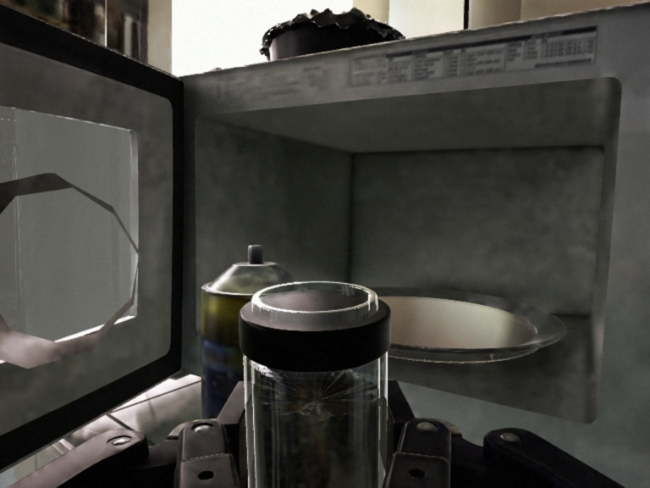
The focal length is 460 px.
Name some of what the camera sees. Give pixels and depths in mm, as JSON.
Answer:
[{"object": "round dish", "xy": [464, 315], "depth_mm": 522}]

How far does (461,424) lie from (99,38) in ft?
4.180

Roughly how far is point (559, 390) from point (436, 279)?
331 mm

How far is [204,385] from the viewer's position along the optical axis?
0.241 meters

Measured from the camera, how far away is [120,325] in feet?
1.253

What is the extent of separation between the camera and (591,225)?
569 mm

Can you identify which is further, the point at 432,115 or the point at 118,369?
the point at 432,115

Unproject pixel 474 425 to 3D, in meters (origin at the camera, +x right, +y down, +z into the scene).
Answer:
(0.106, 0.129, 0.328)

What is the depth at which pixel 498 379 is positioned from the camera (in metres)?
0.364

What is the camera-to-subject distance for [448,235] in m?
0.659

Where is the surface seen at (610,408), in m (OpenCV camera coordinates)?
(0.176, 0.102, 0.285)

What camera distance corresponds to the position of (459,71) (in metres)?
0.317

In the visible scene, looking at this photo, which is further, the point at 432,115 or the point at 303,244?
the point at 303,244

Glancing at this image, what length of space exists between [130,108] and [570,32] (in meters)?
0.323

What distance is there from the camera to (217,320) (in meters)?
0.230

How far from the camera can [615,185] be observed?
276mm

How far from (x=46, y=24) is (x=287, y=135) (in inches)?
11.52

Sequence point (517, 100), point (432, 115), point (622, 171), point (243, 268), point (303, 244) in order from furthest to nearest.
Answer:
point (303, 244) → point (432, 115) → point (517, 100) → point (622, 171) → point (243, 268)
